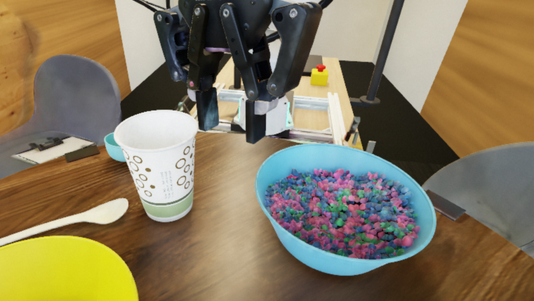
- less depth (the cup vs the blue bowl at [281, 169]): the cup
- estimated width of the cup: 7 centimeters
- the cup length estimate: 13 centimeters
